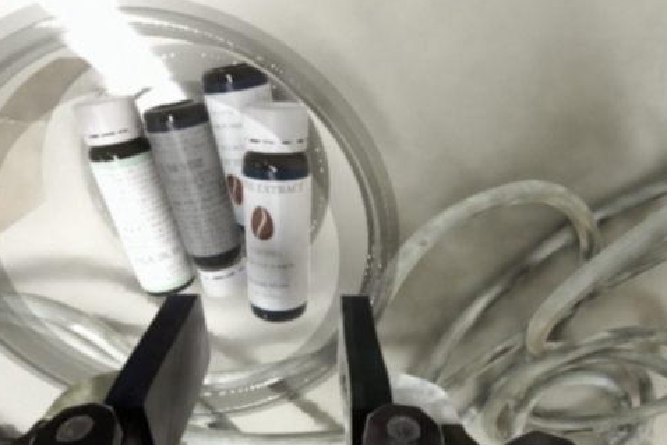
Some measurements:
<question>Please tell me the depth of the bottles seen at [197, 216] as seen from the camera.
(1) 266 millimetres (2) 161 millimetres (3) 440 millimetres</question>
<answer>(2) 161 millimetres</answer>
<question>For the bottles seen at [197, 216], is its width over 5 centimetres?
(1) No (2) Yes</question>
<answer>(1) No</answer>
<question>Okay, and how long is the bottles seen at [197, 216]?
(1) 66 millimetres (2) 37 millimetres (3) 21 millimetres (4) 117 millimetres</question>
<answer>(1) 66 millimetres</answer>
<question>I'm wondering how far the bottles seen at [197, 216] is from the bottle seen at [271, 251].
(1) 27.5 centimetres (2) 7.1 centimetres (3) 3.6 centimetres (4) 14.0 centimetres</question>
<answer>(3) 3.6 centimetres</answer>
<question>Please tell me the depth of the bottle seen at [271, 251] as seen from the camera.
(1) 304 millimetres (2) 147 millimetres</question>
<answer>(2) 147 millimetres</answer>
